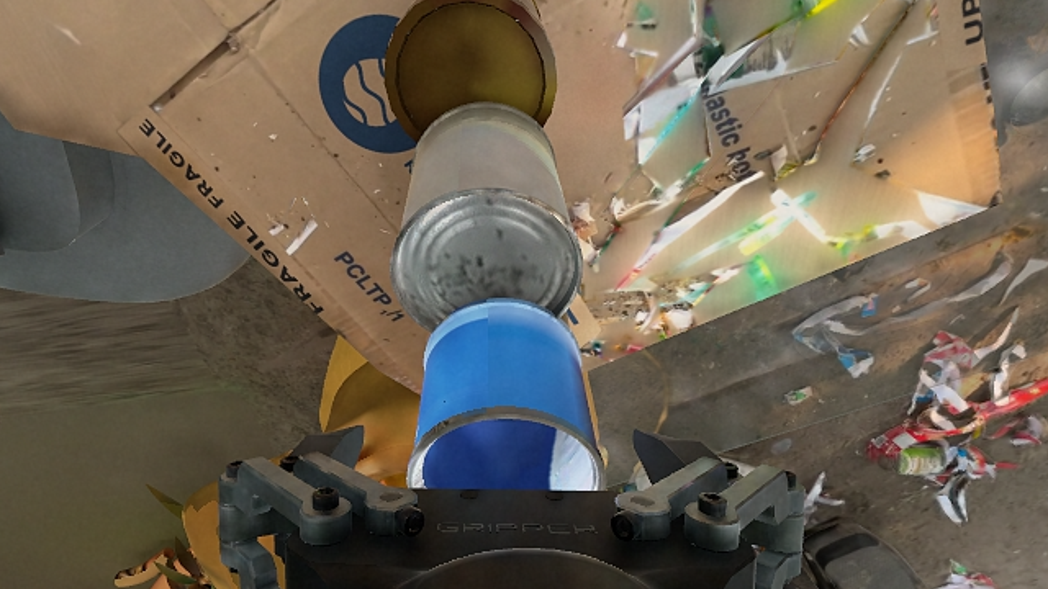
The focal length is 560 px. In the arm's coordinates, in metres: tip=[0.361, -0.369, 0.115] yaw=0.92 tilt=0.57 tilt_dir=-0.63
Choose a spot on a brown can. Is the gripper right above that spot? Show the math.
Brown can: at (503, 40)
Spot straight below the gripper: (494, 379)
Error right in the picture ≈ 0.004 m
Error up in the picture ≈ 0.116 m
Picture right, in the arm's axes = (cos(yaw), sin(yaw)) = (cos(0.92), sin(0.92)) = (0.606, 0.796)
Picture up, in the arm's axes = (-sin(yaw), cos(yaw)) = (-0.796, 0.606)
Move = error right × picture right + error up × picture up = 0.004 × (0.606, 0.796) + 0.116 × (-0.796, 0.606) = (-0.090, 0.073) m
New position = tip + move = (0.361, -0.369) + (-0.090, 0.073) = (0.271, -0.296) m
Length of the move = √((-0.090)² + 0.073²) = 0.116 m
Lined up (within 0.02 m)? 0.116 ≥ 0.02, so no
